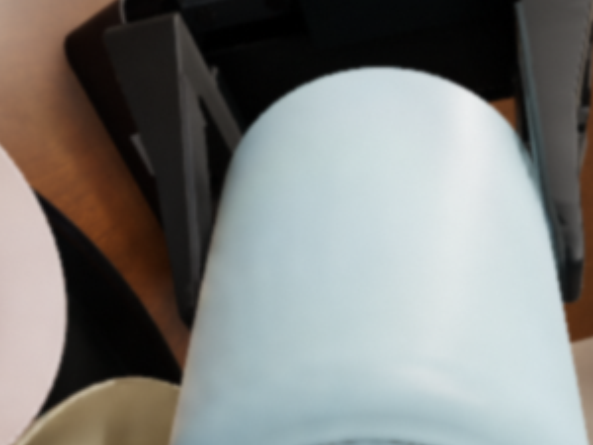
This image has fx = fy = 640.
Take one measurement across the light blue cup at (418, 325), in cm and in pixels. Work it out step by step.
Real size ≈ 5.4 cm
Edges: (194, 325), (566, 325)
Size in pixels = 566 − 194 = 372 px
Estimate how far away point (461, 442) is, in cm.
7.1
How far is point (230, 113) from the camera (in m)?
0.184
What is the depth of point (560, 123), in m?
0.129
